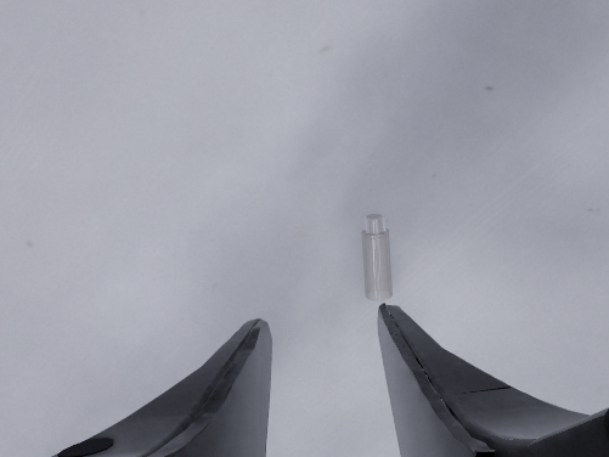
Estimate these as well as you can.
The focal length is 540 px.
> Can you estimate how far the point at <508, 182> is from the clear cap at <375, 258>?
5.4 cm
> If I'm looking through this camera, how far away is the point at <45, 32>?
18.9 cm
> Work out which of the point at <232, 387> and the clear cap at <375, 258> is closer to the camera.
the point at <232, 387>
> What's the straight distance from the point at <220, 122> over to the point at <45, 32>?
6.5 cm
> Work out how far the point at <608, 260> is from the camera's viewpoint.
18.9 cm
